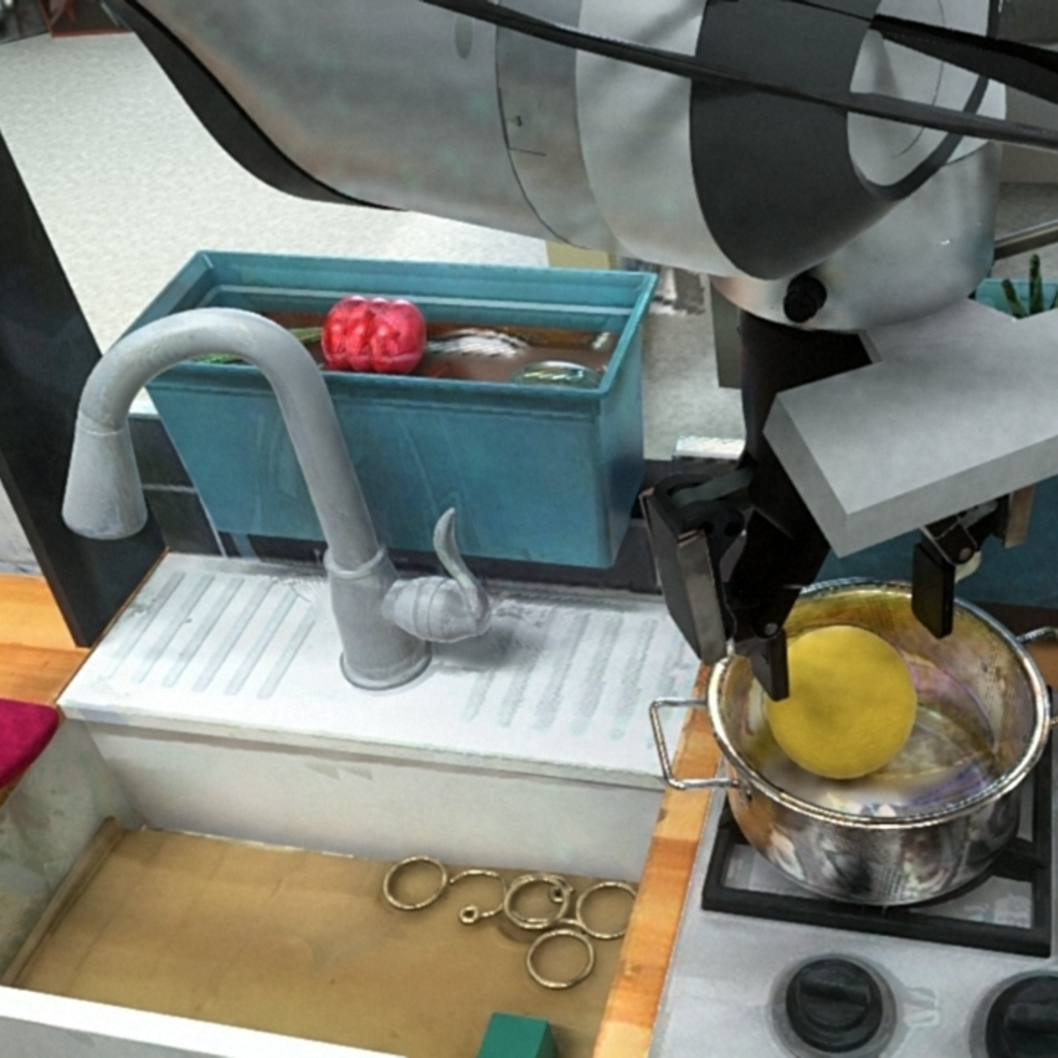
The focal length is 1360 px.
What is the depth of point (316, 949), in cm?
68.6
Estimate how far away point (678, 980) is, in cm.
53.2
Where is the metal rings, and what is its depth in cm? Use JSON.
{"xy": [523, 923], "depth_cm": 67.7}
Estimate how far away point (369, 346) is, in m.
0.65
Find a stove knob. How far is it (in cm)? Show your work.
Position in the image: (847, 1001)
Opposite edges: (784, 1005), (883, 1005)
Span in the image = 883 - 784 = 99 px
True span ≈ 3.7 cm
Depth = focal length · true span / span in the image = 1360 · 3.7 / 99 = 50.8 cm
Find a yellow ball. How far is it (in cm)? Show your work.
Position in the image: (819, 720)
Opposite edges: (811, 771), (875, 635)
Span in the image = √((875 - 811)² + (771 - 635)²) = 150 px
True span ≈ 6.1 cm
Depth = focal length · true span / span in the image = 1360 · 6.1 / 150 = 55.3 cm
